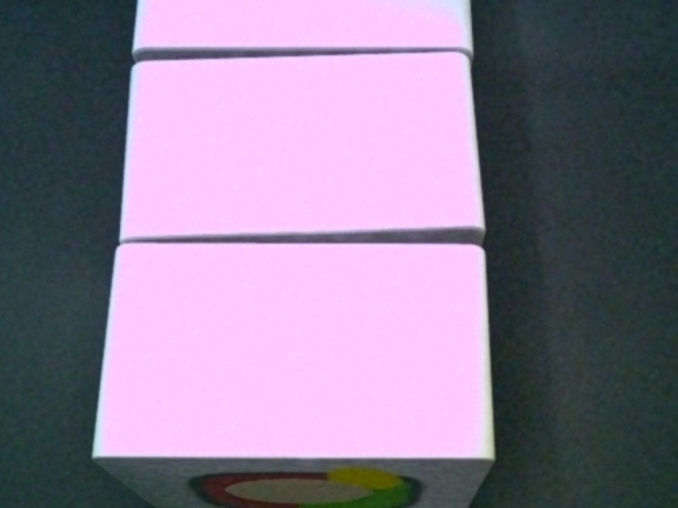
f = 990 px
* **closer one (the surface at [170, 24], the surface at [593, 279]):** The surface at [170, 24].
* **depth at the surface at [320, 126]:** 4.1 in.
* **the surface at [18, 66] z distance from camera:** 6.0 in.
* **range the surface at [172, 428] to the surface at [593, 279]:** 2.7 in.
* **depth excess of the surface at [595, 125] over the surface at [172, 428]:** 2.2 in.
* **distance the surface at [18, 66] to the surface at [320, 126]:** 2.8 in.
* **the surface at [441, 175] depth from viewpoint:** 4.0 in.
